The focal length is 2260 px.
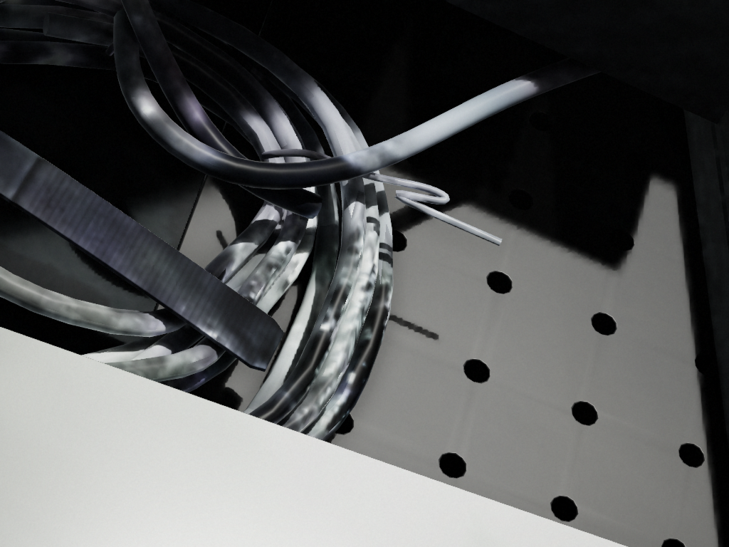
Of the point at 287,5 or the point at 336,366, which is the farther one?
the point at 287,5

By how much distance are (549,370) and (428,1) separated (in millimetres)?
105

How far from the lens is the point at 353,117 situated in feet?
1.70

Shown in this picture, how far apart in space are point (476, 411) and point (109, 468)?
115 millimetres

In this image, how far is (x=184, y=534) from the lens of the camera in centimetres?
38.5

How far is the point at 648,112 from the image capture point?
547mm

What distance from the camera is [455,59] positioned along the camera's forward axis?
1.763 feet

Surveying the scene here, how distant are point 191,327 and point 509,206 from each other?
0.10m

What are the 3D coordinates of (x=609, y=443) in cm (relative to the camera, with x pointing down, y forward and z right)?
(3.7, 48.7, 5.3)

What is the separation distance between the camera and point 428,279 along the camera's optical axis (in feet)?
1.63

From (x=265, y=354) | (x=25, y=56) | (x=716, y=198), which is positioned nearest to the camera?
(x=265, y=354)

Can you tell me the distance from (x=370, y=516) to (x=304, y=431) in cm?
5.9

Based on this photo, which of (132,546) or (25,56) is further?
(25,56)

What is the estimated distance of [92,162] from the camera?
0.49 m

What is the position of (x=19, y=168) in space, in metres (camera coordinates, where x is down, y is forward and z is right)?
(-0.020, 0.437, -0.067)

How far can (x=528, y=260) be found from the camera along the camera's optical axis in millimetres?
509

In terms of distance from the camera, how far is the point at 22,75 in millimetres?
494
